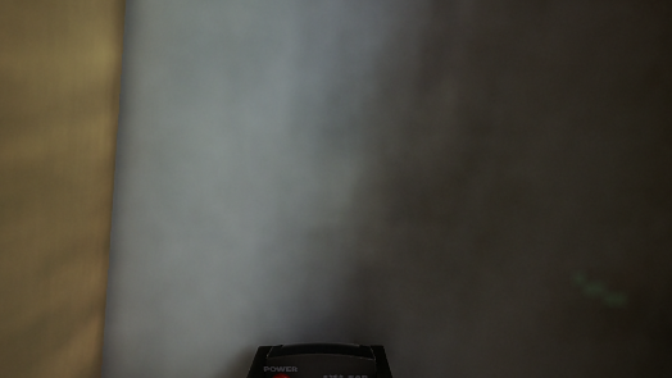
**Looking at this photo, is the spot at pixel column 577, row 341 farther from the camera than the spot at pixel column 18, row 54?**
yep

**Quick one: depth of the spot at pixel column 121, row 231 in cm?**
14.5cm

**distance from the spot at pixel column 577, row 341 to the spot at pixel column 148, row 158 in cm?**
24.7cm

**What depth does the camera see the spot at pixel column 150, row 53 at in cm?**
13.7cm

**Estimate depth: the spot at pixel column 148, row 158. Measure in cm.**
14.1cm

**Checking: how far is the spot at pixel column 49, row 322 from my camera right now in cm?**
11.7cm

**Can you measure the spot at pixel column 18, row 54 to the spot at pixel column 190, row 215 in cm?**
8.3cm

